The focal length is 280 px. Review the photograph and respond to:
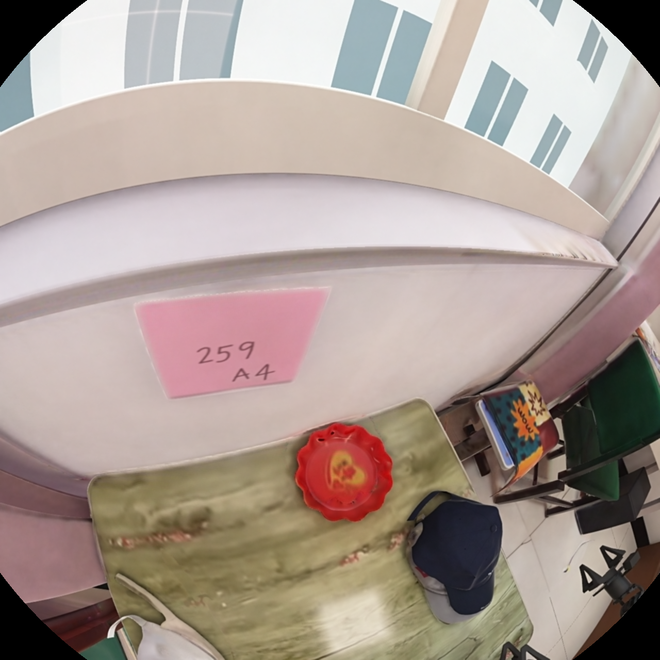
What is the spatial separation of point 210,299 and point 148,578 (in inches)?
21.22

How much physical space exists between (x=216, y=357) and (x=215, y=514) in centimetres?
37.4

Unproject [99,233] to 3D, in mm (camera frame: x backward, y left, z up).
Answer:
(-126, 142, 59)

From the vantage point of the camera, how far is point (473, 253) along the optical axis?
8.25 inches

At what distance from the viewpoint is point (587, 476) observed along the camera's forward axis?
2.028 ft

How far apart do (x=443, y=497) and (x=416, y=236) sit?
1.882 ft

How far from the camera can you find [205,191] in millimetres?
172

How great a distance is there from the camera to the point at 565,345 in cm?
76.9

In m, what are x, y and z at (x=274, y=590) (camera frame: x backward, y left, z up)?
(-0.341, 0.099, -0.460)

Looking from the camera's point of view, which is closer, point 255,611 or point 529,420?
point 255,611

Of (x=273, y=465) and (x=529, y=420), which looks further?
(x=529, y=420)

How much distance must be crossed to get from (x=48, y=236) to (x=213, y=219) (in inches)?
4.95

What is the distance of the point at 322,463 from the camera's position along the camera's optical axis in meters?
0.517

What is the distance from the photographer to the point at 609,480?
0.616m

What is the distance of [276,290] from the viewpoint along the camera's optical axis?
0.657 ft

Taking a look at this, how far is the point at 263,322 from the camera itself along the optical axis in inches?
8.76

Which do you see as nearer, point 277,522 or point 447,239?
point 447,239
